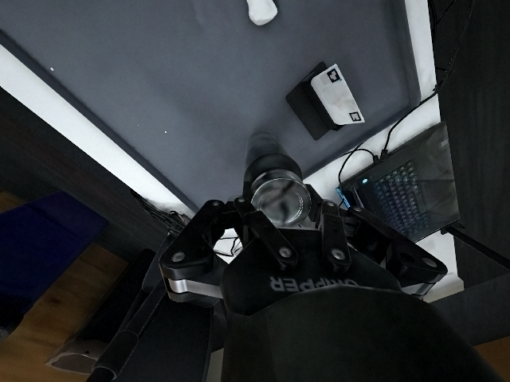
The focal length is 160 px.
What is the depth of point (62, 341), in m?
1.056
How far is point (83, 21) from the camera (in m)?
0.282
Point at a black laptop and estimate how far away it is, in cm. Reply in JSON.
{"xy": [402, 193], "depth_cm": 47.9}
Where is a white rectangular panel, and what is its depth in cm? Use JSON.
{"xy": [339, 103], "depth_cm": 31.7}
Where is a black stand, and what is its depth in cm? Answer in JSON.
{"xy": [308, 99], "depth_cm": 35.9}
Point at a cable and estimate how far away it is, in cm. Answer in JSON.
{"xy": [464, 29], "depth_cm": 30.6}
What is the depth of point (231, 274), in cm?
6.9
